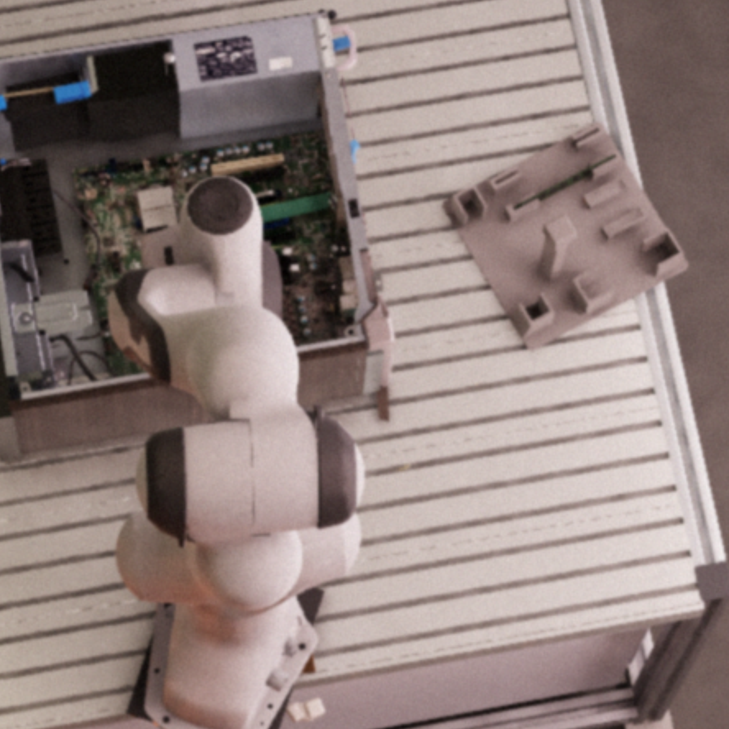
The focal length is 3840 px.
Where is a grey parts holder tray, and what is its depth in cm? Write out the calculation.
Position in the image: (577, 273)
Opposite edges: (484, 278), (644, 192)
Size in pixels = √((644 - 484)² + (278 - 192)²) = 182 px
Actual size ≈ 22.1 cm
Distance from the camera = focal length × actual size / size in pixels = 3840 × 22.1 / 182 = 466.3 cm
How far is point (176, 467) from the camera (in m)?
3.67
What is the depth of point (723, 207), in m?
5.44
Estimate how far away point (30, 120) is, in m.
4.41
